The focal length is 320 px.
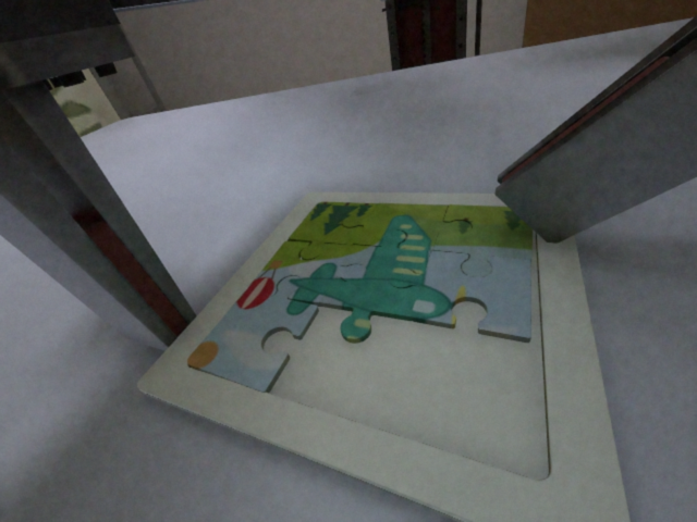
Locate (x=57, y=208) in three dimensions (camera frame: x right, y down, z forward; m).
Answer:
(-0.061, -0.011, 0.067)

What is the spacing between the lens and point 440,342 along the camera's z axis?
0.259 ft

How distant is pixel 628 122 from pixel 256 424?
0.346 ft

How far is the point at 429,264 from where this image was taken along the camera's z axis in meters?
0.098

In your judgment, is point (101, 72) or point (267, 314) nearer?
point (101, 72)

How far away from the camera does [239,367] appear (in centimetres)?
8.3

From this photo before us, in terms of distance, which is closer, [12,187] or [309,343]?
[12,187]

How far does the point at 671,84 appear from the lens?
6.3cm

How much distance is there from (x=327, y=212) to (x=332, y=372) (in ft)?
0.247

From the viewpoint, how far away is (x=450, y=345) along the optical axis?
0.255 feet

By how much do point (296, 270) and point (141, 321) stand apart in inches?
1.85

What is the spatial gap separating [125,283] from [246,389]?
0.041 metres

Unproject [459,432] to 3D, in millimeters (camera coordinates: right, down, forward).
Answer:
(22, 34, 63)

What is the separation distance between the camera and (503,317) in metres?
0.079

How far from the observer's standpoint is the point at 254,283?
0.108 m

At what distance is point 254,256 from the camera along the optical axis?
0.400 feet

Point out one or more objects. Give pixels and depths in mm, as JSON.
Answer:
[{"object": "jigsaw puzzle board", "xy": [550, 413], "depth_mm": 60}]
